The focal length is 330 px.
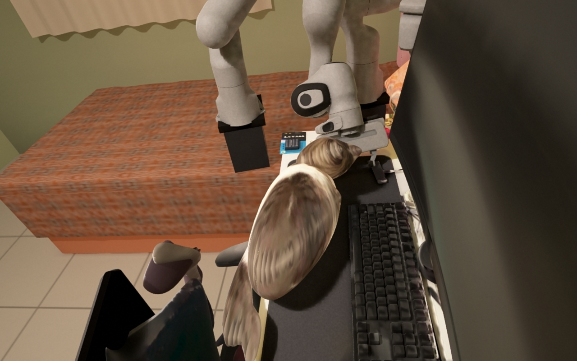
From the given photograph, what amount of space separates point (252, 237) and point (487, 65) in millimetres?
505

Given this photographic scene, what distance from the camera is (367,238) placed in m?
0.732

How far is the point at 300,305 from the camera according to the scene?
661mm

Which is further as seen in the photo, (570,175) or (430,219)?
(430,219)

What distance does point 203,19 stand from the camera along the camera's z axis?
36.14 inches

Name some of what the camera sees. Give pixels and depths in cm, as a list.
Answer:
- black rounded bar (379, 172): 91.8 cm
- black keyboard (401, 335): 56.7 cm

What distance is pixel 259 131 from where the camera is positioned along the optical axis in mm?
1216

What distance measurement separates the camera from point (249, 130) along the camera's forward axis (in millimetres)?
1206

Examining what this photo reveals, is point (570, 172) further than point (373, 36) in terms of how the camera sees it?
No

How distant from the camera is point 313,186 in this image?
0.712 m

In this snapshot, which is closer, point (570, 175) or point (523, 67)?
point (570, 175)

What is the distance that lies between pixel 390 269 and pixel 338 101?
44.2 centimetres

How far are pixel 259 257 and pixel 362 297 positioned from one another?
209 mm

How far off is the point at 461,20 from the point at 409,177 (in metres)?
0.310

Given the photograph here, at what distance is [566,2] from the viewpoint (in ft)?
1.022

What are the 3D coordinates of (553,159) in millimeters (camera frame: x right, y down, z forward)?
(244, -19, 306)

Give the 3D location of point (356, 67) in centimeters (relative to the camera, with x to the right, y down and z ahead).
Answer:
(23.1, -38.6, 113.4)

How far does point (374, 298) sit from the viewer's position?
62.6 cm
